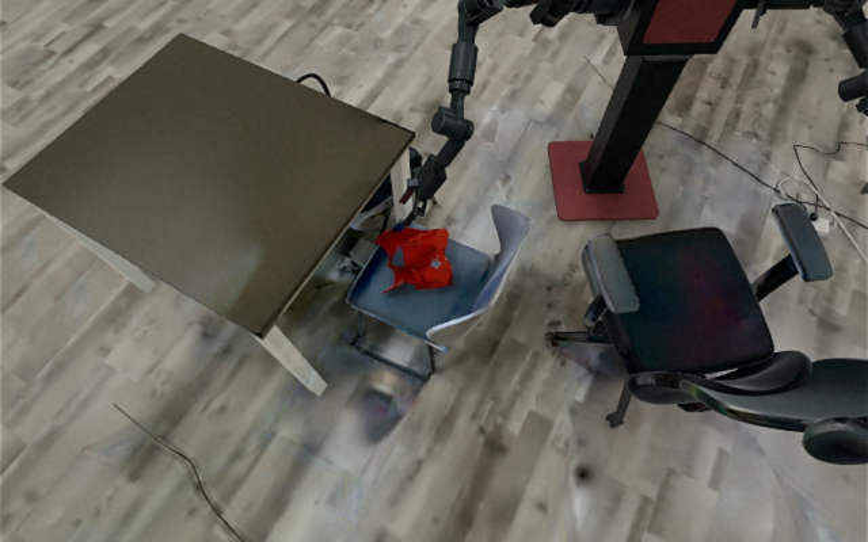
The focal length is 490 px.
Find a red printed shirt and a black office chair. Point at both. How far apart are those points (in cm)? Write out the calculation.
Red printed shirt: at (426, 268), depth ≈ 161.2 cm
Black office chair: at (670, 304), depth ≈ 158.8 cm
Difference across the image ≈ 80.2 cm
Depth difference = 161.2 − 158.8 = 2.4 cm
Total distance = √(difference across the image² + depth difference²) = √(80.2² + 2.4²) = 80.2 cm
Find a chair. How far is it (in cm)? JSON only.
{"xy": [482, 275], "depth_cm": 169.6}
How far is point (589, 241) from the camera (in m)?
1.45
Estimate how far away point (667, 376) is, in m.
1.35
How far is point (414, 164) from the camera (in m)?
1.96
